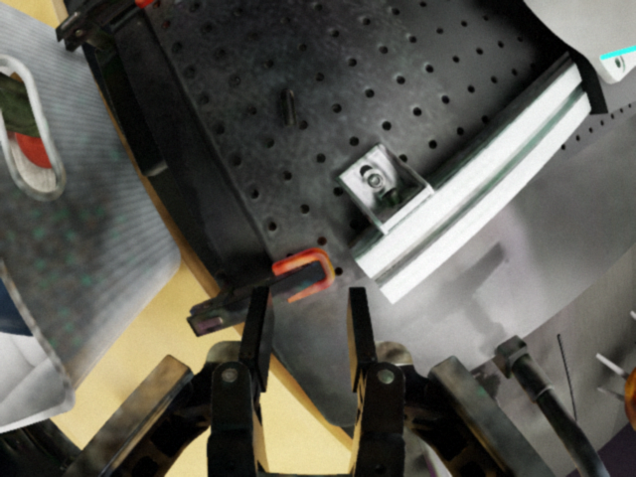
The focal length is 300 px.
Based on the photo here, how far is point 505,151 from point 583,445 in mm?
234

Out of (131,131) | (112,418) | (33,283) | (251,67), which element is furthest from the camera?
(131,131)

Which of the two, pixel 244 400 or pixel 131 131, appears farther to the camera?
pixel 131 131

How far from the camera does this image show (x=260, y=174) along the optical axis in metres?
0.198

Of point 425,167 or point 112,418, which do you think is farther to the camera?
point 425,167

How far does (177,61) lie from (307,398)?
0.340 meters

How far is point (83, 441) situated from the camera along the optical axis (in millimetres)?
317

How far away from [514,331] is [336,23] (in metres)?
0.315

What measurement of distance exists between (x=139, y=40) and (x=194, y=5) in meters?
0.056

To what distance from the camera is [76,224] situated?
0.129 m

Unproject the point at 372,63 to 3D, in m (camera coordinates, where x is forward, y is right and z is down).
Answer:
(0.182, 0.037, -0.121)

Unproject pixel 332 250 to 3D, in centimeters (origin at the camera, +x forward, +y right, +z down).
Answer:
(21.1, 1.0, 0.9)

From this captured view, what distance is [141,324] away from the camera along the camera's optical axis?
0.838ft

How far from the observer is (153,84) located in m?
0.190

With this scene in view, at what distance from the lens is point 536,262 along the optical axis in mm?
233

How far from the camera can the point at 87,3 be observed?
129 millimetres

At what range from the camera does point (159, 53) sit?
7.25 inches
